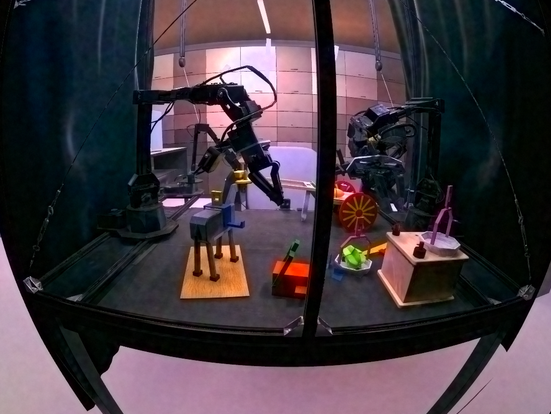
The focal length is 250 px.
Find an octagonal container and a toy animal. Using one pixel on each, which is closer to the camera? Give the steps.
Octagonal container: pixel (449, 248), depth ≈ 37.2 cm
Toy animal: pixel (208, 220), depth ≈ 50.5 cm
Compare the depths: 37.2 < 50.5
Answer: octagonal container
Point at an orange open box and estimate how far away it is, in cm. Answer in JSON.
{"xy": [287, 278], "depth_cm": 47.5}
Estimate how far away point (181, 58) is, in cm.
100.6
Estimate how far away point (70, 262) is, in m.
0.59
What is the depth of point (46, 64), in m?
0.43
